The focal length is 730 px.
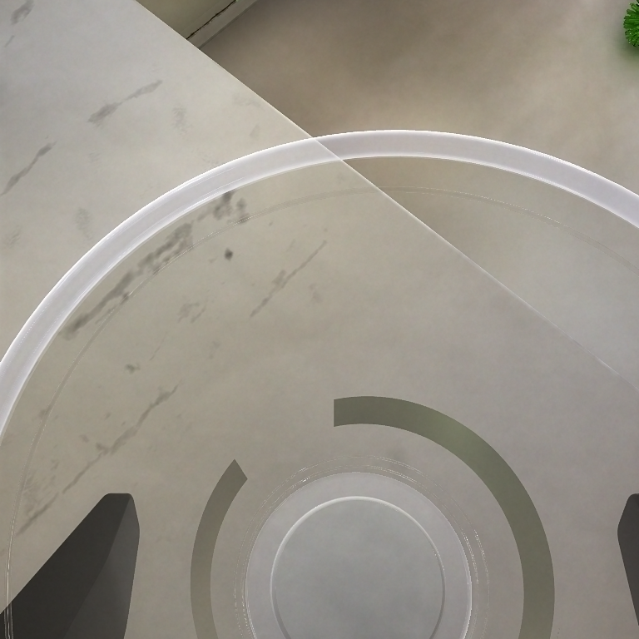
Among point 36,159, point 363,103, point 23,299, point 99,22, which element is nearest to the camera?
point 23,299

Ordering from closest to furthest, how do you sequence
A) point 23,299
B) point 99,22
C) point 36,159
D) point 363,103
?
point 23,299, point 36,159, point 99,22, point 363,103

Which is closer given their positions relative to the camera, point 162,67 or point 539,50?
point 162,67

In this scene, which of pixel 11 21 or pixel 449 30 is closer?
pixel 11 21

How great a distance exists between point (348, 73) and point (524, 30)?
5.40 inches

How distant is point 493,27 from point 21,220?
0.42m

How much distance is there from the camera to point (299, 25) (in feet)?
1.82

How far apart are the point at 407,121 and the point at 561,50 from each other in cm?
13.1

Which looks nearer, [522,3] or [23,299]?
[23,299]

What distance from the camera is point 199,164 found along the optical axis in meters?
0.25

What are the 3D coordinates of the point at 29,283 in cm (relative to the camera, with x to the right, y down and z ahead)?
(-9.2, -1.1, 23.0)

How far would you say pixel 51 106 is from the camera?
258 mm

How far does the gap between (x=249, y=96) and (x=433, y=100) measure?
0.29 metres

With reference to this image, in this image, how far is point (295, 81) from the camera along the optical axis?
1.746ft

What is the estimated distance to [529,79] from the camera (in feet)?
1.72

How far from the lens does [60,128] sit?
9.99 inches

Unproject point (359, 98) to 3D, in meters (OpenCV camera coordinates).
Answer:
(0.028, -0.159, 0.524)

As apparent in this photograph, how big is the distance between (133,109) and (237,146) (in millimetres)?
41

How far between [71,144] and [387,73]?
1.095 feet

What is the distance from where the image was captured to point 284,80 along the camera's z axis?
0.53 meters

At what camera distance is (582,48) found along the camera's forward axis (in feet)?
1.75

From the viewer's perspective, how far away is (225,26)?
1.819 feet

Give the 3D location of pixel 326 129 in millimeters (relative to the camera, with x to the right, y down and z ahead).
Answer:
(5, -134, 514)
